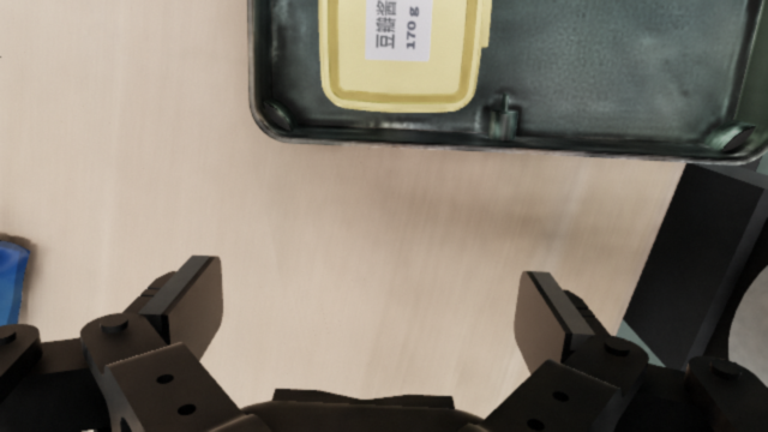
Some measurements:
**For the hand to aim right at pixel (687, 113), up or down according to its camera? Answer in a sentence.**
To be aimed dead at pixel (687, 113), I should move in my camera view up.

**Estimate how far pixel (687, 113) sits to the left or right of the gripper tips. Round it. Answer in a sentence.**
For the fingers to line up with pixel (687, 113), the hand should shift 0.18 m to the right.

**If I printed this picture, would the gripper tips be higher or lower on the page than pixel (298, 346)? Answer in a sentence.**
In the picture, the gripper tips appear higher than pixel (298, 346).

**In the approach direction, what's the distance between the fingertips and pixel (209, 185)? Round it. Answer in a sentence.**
The forward offset of pixel (209, 185) from the gripper's fingertips along the approach axis is 0.17 m.

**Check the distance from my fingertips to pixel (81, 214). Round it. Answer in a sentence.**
Pixel (81, 214) is located 0.25 m from the end effector's fingertips.

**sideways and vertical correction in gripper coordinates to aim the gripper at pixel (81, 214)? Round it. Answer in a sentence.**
The in-plane displacement from the gripper axis to pixel (81, 214) amounts to 0.19 m to the left and 0.03 m down.

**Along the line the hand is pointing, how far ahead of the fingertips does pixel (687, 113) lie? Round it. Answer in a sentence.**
The fingertips would draw level with pixel (687, 113) after a forward move of 0.16 m.

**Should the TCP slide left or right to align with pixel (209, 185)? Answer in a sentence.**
Relative to my fingers, pixel (209, 185) is on my left.

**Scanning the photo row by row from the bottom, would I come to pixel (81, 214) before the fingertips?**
No.

